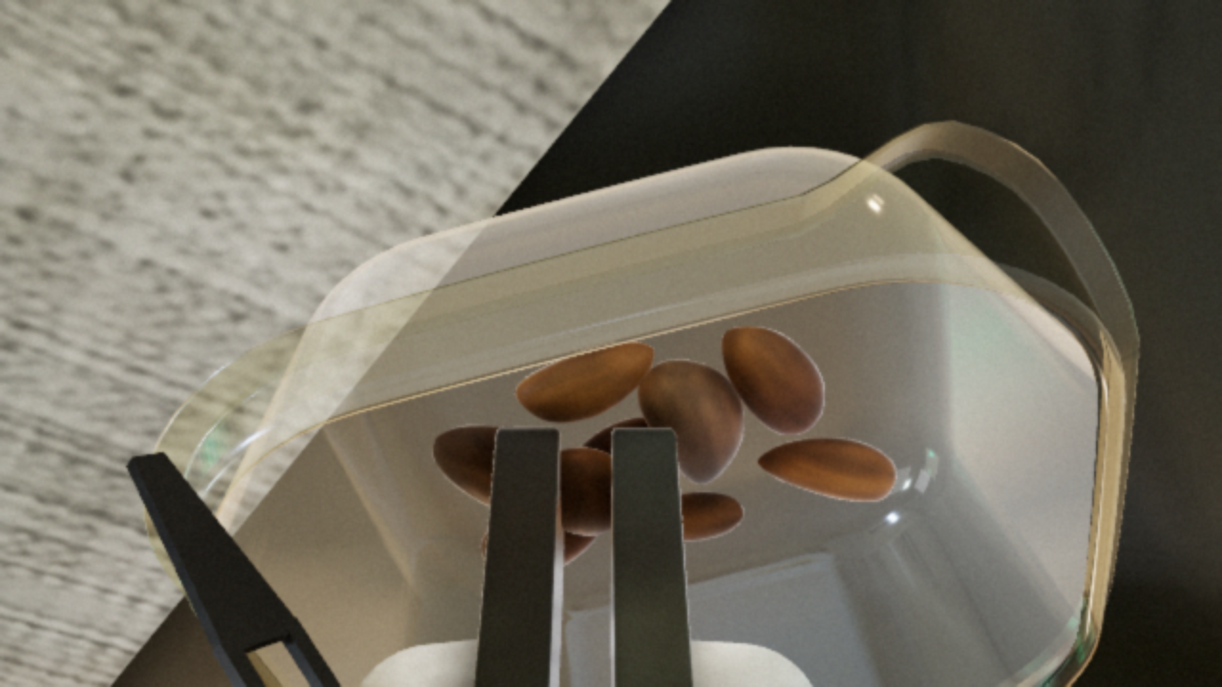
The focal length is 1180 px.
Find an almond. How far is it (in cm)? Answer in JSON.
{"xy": [871, 472], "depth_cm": 15.1}
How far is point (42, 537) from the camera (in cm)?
15.4
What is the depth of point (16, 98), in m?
0.113
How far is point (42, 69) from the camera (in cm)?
11.2
